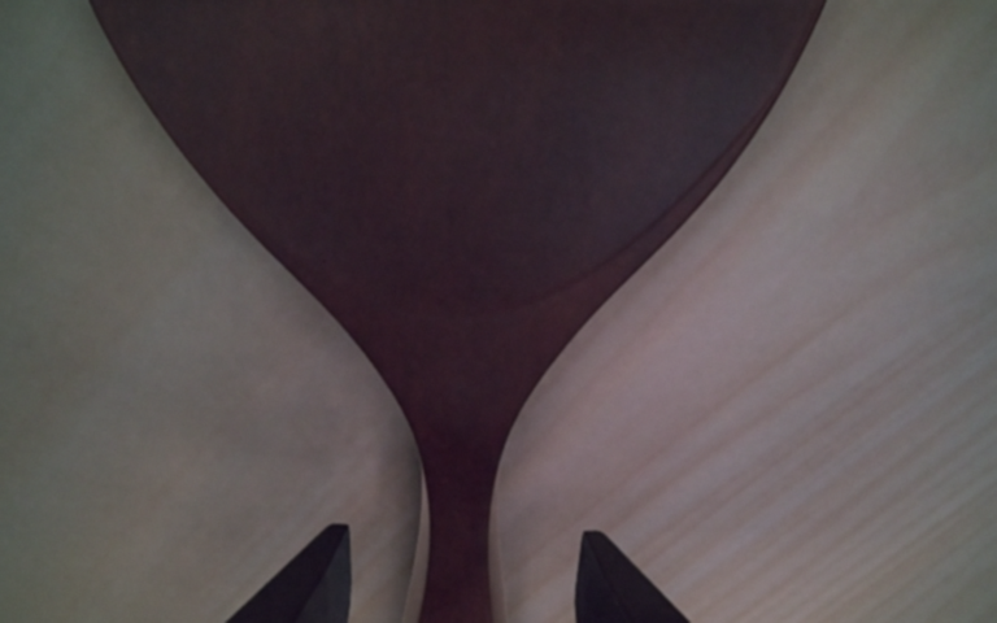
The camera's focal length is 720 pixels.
does the gripper's pointing line pass within 3 cm of the point at (721,354) -> No
What planar nudge makes the fingers point straight at the point at (863,574) in cm? -> 8.9 right / 4.1 down
What move do the gripper fingers need, in their own frame, to reach the point at (422,574) in cm? -> 0.7 left / 0.9 down / 0.6 forward
What is the depth value of the point at (863,574) in cm? Number only. -> 16.3
The point at (721,354) — how far ahead of the fingertips along the approach axis in cm? Number only. -> 2.1
